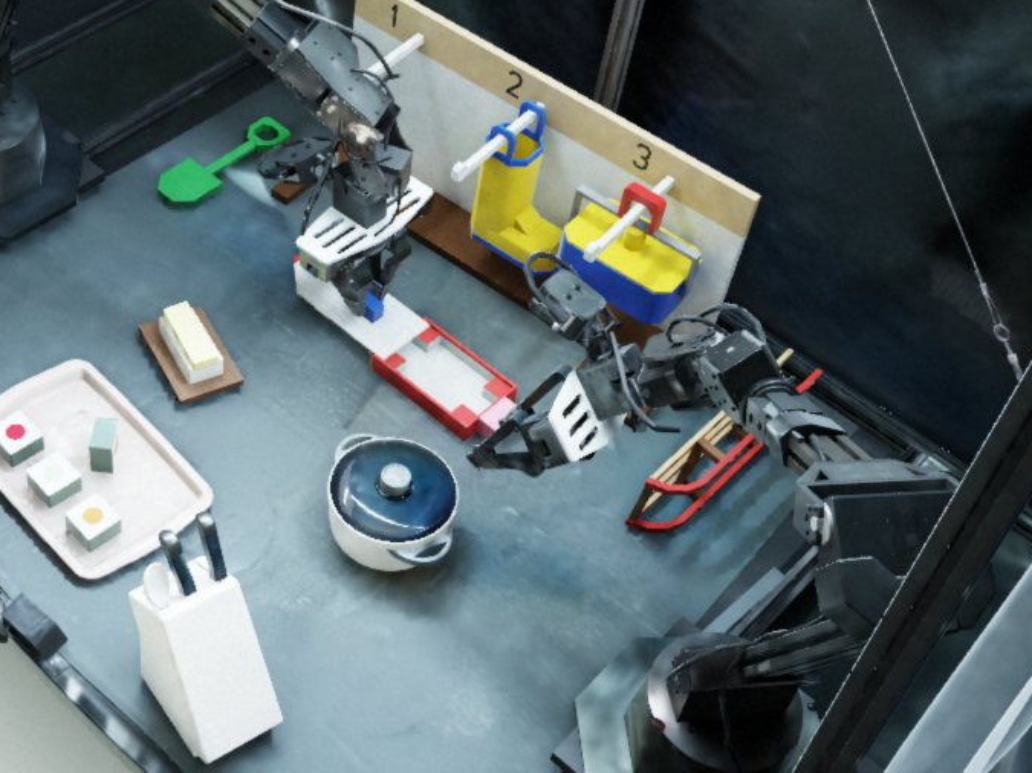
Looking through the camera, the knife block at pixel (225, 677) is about 4 feet away.
